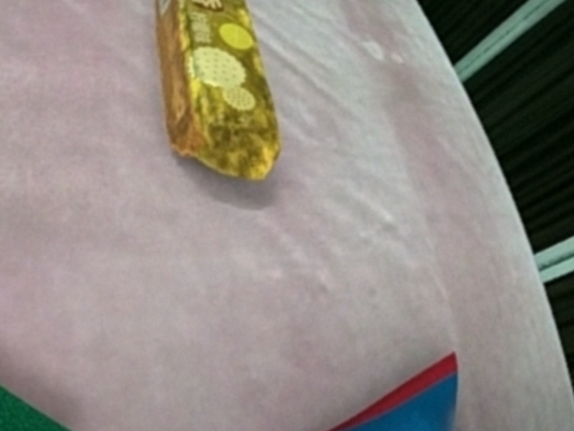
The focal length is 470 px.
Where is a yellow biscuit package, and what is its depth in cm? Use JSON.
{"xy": [214, 124], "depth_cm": 25.2}
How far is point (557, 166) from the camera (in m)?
0.806
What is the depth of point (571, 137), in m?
0.779
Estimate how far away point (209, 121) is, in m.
0.252
